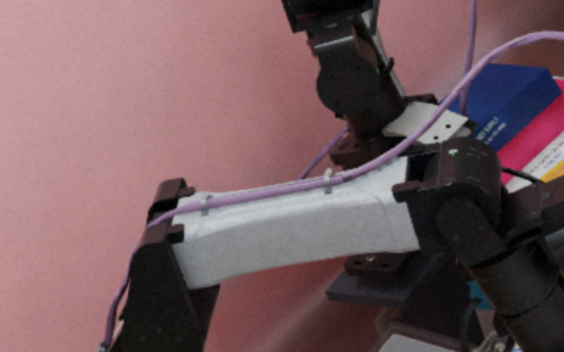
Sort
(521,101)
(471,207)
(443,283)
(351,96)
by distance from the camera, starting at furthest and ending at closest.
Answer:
(521,101) → (443,283) → (351,96) → (471,207)

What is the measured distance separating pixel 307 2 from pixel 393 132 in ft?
0.475

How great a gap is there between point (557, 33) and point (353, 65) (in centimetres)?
28.8

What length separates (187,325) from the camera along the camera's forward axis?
4.792ft

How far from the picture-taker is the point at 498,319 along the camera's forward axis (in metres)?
1.469

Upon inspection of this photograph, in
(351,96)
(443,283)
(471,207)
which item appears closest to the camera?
(471,207)

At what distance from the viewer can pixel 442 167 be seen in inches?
55.44

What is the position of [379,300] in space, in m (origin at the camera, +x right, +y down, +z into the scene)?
(0.102, 0.131, 2.040)

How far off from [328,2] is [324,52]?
80 mm

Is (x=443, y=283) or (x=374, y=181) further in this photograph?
(x=443, y=283)

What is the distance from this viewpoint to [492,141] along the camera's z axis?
90.15 inches

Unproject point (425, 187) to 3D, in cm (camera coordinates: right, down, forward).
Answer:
(10.2, 0.8, 139.0)

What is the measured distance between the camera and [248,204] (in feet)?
4.726

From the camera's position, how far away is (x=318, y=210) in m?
1.419

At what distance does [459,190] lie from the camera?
1385mm

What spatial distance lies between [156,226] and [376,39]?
2.001 feet

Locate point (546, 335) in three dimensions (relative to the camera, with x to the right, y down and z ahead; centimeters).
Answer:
(19.7, 11.9, 144.8)

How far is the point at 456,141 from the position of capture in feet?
4.699

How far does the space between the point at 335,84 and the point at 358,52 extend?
3.5cm

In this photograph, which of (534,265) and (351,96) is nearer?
(534,265)

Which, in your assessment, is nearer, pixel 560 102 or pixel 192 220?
pixel 192 220

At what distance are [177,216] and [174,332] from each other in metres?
0.088

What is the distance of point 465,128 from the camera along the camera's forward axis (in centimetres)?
178.5
